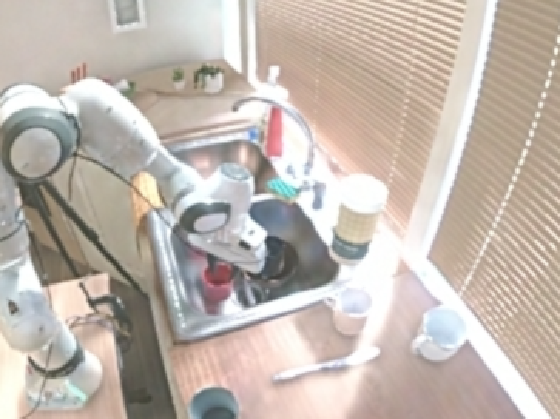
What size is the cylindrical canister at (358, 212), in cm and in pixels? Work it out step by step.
Real size ≈ 22.3 cm
Endpoints: (345, 264), (367, 177)
Size in pixels = √((367 - 345)² + (264 - 177)²) = 90 px
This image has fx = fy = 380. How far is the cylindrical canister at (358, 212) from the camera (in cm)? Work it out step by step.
Depth = focal length · real size / size in pixels = 380 · 22.3 / 90 = 94.2 cm
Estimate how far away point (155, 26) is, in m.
1.89
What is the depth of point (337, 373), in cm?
72.6
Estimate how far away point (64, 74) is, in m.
1.85
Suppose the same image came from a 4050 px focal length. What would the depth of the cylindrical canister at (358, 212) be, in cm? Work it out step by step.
Depth = focal length · real size / size in pixels = 4050 · 22.3 / 90 = 1003.5 cm
